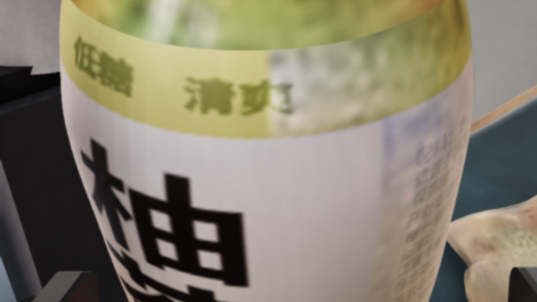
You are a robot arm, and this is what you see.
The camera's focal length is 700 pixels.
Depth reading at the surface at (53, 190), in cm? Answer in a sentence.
It's roughly 42.3 centimetres from the lens.
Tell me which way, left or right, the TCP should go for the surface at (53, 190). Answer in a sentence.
That's left.
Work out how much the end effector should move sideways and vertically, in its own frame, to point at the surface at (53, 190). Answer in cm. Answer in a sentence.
Go 15.1 centimetres left and 5.6 centimetres down.
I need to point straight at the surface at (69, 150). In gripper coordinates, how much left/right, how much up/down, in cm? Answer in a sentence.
Move the gripper 14.0 centimetres left and 3.0 centimetres down.
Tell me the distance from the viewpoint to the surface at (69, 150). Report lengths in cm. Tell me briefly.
Roughly 41.7 centimetres.
